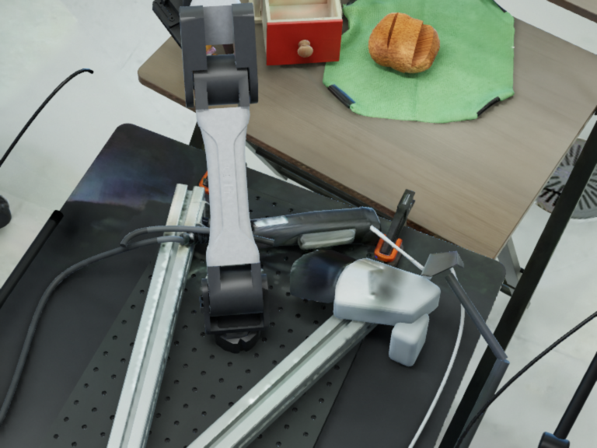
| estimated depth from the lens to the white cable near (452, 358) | 1.55 m. |
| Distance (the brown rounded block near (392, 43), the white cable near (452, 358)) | 0.56 m. |
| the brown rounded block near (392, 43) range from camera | 1.88 m. |
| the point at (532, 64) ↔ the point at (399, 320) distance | 0.60 m. |
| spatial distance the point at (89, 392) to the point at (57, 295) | 0.16 m. |
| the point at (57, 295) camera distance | 1.64 m. |
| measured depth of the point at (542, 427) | 2.37 m. |
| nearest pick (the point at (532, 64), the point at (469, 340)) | The point at (469, 340). |
